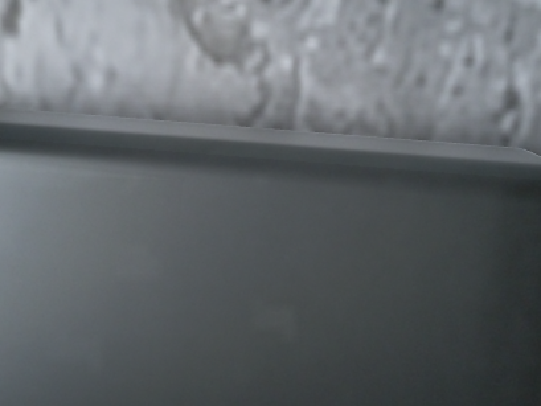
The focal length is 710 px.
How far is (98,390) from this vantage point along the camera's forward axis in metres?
0.072

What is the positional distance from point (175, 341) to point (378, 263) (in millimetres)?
22

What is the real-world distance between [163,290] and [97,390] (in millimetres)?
13

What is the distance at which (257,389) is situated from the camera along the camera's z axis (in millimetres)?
72

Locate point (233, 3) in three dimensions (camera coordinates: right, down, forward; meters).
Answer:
(-0.004, -0.023, 0.082)

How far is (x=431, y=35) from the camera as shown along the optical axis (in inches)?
3.25

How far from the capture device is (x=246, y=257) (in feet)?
0.226

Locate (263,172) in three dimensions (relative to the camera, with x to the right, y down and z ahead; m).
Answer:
(-0.001, -0.003, 0.067)

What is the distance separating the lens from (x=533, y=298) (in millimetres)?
70

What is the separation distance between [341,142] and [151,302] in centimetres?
2.6

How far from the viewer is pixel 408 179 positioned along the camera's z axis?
68mm

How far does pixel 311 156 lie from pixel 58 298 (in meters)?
0.029

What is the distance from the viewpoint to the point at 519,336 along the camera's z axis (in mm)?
71

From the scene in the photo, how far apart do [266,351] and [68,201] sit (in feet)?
0.080

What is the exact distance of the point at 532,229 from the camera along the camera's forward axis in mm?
68

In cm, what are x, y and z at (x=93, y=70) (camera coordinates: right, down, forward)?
(-2.1, -1.6, 8.4)

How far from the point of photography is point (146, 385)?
7.2 cm
